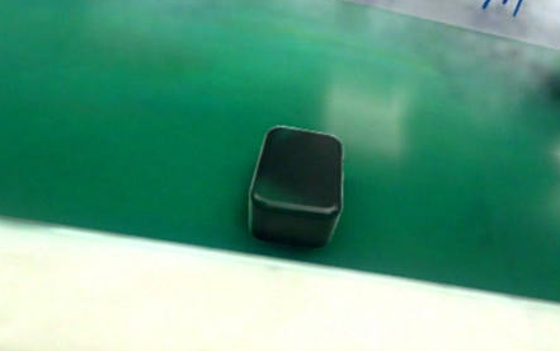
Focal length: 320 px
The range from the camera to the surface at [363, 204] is 17.4 cm.
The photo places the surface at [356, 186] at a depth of 18.2 cm.
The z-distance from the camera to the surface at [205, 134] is 20.1 cm.
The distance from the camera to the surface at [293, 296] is 13.7 cm.
